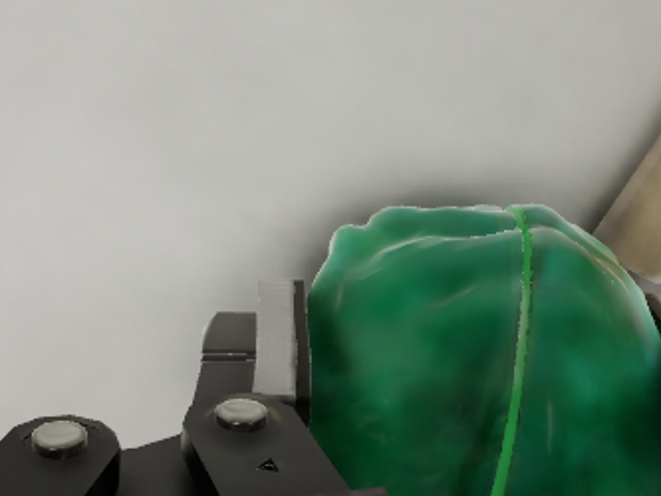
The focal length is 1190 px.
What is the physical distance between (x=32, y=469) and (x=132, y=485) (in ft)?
0.037

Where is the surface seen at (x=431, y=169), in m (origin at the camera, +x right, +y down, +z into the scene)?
(0.015, -0.012, 0.177)

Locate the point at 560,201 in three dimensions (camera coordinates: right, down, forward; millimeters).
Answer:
(34, -7, 180)

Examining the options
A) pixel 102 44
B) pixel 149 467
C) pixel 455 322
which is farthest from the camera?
pixel 102 44

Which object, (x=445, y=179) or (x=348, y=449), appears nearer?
(x=348, y=449)

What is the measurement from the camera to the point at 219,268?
18.1 cm

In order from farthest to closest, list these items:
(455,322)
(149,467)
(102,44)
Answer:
1. (102,44)
2. (455,322)
3. (149,467)

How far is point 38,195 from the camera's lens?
0.574ft

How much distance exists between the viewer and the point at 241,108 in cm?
17.2

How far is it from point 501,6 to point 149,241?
61mm

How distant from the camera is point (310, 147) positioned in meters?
0.175

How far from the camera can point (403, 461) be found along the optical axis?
13.9cm

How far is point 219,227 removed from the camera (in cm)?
17.8

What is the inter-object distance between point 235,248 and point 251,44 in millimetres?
31

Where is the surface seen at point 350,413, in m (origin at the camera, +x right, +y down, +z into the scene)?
(0.002, 0.020, 0.142)

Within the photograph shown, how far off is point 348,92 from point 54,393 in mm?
67

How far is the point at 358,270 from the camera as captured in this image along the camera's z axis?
0.513 feet

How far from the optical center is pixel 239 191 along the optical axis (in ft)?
0.579

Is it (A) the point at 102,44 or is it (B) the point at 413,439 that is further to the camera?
(A) the point at 102,44

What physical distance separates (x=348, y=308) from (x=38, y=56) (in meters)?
0.058

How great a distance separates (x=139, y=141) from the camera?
173 mm

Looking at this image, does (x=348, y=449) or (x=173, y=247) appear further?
(x=173, y=247)
